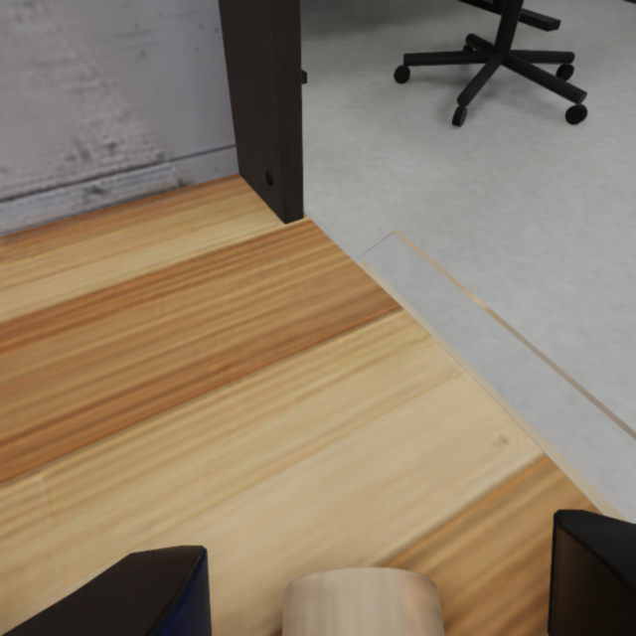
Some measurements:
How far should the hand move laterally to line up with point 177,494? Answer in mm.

44 mm left, roughly.

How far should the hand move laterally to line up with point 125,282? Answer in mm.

77 mm left, roughly.

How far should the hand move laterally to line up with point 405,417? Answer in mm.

14 mm right, roughly.

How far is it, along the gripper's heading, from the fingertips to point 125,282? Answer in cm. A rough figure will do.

Around 10 cm to go.

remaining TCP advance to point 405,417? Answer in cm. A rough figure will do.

Approx. 6 cm.

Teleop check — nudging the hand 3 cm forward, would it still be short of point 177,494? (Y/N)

Y

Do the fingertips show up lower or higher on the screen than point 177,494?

In the shot, the fingertips appear lower than point 177,494.

